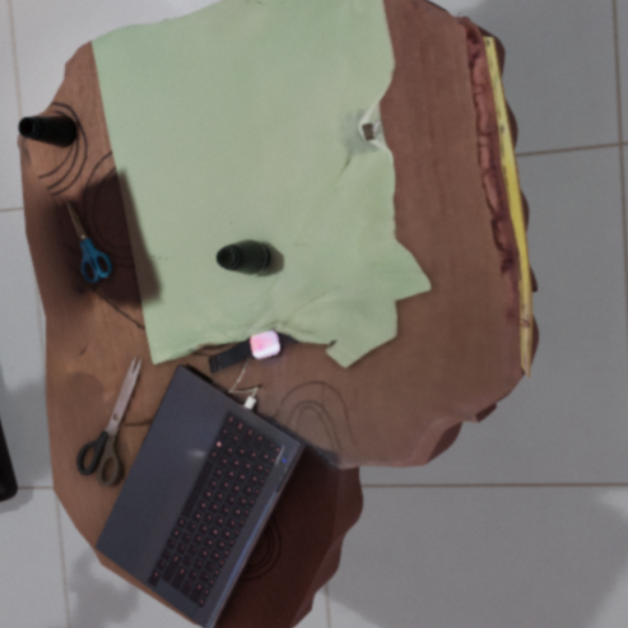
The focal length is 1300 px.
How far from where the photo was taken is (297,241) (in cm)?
182.9

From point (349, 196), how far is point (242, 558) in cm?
52.4

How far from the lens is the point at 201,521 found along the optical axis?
186.6 centimetres

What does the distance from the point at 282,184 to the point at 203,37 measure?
23.8 centimetres

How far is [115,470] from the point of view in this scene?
75.87 inches

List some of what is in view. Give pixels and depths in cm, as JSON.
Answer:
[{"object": "dark grey laptop", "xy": [157, 525], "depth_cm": 189.7}, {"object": "large scissors", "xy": [107, 436], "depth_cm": 193.7}]

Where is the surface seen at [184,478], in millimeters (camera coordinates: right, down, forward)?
(-189, 240, 1876)

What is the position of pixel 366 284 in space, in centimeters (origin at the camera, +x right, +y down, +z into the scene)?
(7.1, -4.0, 179.4)

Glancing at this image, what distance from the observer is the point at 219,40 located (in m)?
1.849

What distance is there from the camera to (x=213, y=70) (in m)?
1.855

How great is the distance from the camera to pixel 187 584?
6.160ft

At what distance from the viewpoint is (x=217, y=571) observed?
1857 millimetres

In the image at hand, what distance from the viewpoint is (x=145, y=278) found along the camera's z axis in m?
1.912

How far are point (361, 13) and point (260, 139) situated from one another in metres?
0.218

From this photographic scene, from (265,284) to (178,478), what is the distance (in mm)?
311
